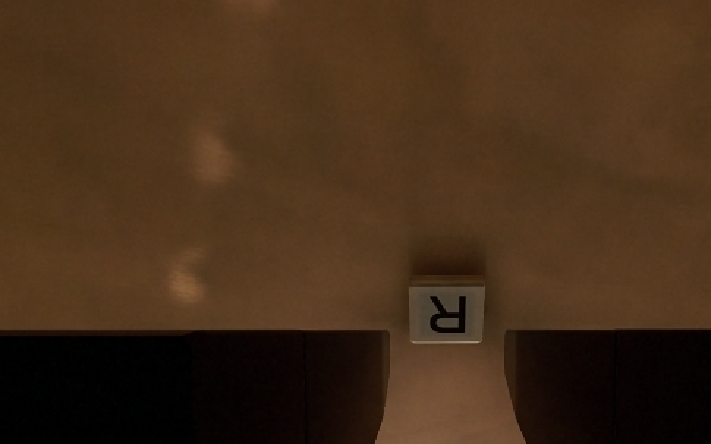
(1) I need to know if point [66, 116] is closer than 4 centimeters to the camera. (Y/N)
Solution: N
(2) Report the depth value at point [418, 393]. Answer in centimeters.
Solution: It's roughly 12.8 centimeters from the lens.
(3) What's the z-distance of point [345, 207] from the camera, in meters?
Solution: 0.105 meters, roughly.
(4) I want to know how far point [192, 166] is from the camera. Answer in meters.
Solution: 0.107 meters or so.
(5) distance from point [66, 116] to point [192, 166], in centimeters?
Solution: Close to 2.7 centimeters.
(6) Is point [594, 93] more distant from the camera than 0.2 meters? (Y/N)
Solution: N
